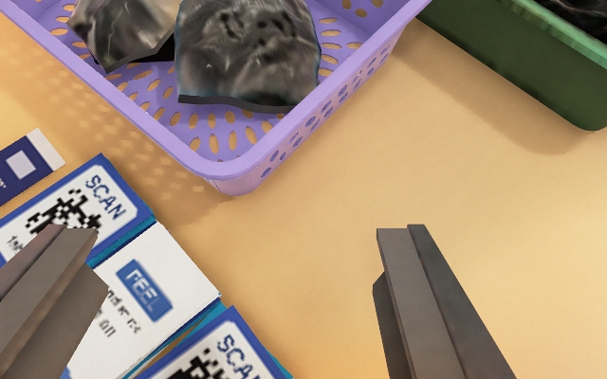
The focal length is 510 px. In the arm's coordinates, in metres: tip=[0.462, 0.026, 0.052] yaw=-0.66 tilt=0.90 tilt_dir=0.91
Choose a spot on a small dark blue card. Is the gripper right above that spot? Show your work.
Small dark blue card: pixel (42, 161)
Spot straight below the gripper: (269, 334)
Gap right in the image ≈ -0.135 m
Gap up in the image ≈ 0.098 m
Image right, in the arm's axes = (cos(yaw), sin(yaw)) = (cos(-0.66), sin(-0.66)) = (0.790, -0.613)
Image up, in the arm's axes = (-sin(yaw), cos(yaw)) = (0.613, 0.790)
Move = gap right * image right + gap up * image up = -0.135 * (0.790, -0.613) + 0.098 * (0.613, 0.790) = (-0.047, 0.160) m
Target = tip + move = (0.462, 0.026) + (-0.047, 0.160) = (0.415, 0.186) m
Length of the move = sqrt((-0.047)^2 + 0.160^2) = 0.167 m
Lined up (within 0.02 m)? 0.167 >= 0.02, so no
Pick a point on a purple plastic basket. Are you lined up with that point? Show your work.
Purple plastic basket: pixel (318, 106)
Spot straight below the gripper: (269, 334)
Gap right in the image ≈ 0.023 m
Gap up in the image ≈ 0.094 m
Image right, in the arm's axes = (cos(yaw), sin(yaw)) = (cos(-0.66), sin(-0.66)) = (0.790, -0.613)
Image up, in the arm's axes = (-sin(yaw), cos(yaw)) = (0.613, 0.790)
Move = gap right * image right + gap up * image up = 0.023 * (0.790, -0.613) + 0.094 * (0.613, 0.790) = (0.076, 0.060) m
Target = tip + move = (0.462, 0.026) + (0.076, 0.060) = (0.538, 0.086) m
Length of the move = sqrt(0.076^2 + 0.060^2) = 0.097 m
Lined up (within 0.02 m)? 0.097 >= 0.02, so no
